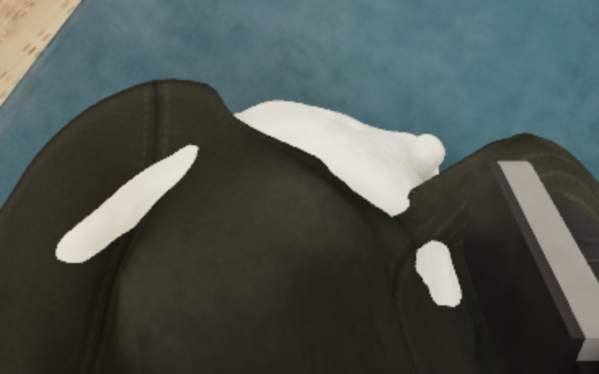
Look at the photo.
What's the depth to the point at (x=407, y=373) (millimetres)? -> Approximately 120 mm.
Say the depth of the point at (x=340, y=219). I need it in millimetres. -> Approximately 119 mm.
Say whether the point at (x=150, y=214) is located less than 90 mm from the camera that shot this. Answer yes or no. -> No
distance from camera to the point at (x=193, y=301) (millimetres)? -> The camera is 103 mm from the point at (x=193, y=301).
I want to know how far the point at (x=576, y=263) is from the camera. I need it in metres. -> Around 0.082 m.
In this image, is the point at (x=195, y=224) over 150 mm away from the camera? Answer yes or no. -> No
